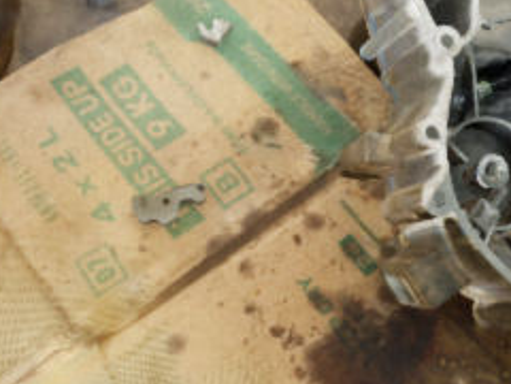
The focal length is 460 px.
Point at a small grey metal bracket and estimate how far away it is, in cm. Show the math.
Position in the image: (186, 195)
Endpoints: (135, 215), (206, 198)
Apparent size = √((206 - 135)² + (215 - 198)²) = 73 px
Real size ≈ 6.0 cm
Distance from the camera = focal length · real size / apparent size = 460 · 6.0 / 73 = 37.8 cm
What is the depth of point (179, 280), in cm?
37.2
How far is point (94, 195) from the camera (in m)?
0.395
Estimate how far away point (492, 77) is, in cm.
38.9
